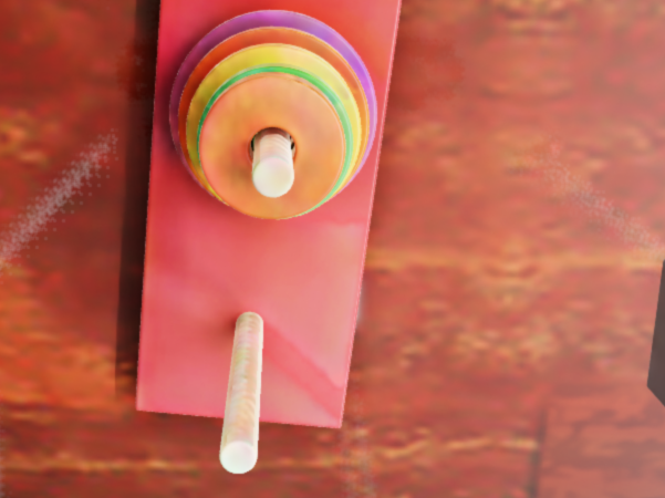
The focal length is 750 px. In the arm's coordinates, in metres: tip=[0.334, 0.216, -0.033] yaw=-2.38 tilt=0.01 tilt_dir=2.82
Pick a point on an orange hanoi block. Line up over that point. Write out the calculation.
Orange hanoi block: at (313, 139)
Spot straight below the gripper: (303, 205)
Offset right in the image ≈ 0.002 m
Offset up in the image ≈ 0.013 m
Image right, in the arm's axes = (cos(yaw), sin(yaw)) = (cos(-2.38), sin(-2.38)) = (-0.724, -0.690)
Image up, in the arm's axes = (-sin(yaw), cos(yaw)) = (0.690, -0.724)
Move = offset right × image right + offset up × image up = 0.002 × (-0.724, -0.690) + 0.013 × (0.690, -0.724) = (0.008, -0.011) m
Goal = tip + move = (0.334, 0.216) + (0.008, -0.011) = (0.342, 0.205) m
Length of the move = √(0.008² + (-0.011)²) = 0.014 m
Lined up before moving (within 0.02 m)? 0.014 < 0.02, so yes
